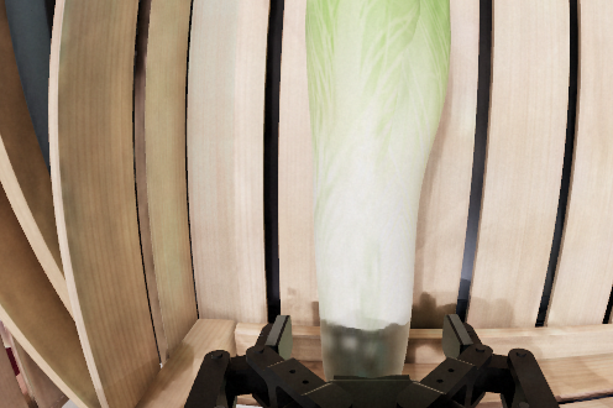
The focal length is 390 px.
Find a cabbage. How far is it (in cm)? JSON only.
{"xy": [380, 5], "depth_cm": 16.8}
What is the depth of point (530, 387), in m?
0.137
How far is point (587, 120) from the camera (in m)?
0.255
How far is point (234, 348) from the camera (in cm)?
28.7
